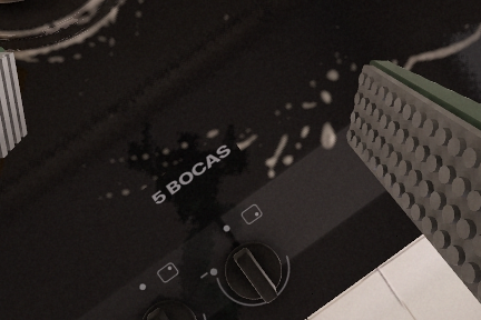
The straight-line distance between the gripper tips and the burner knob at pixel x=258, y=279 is 18.2cm.
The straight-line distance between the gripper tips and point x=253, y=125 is 16.9cm.
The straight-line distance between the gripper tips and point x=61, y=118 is 18.5cm.
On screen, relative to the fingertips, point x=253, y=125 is lower.
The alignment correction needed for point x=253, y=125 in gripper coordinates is 4.2cm right and 7.2cm down.
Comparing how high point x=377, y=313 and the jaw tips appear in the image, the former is lower.
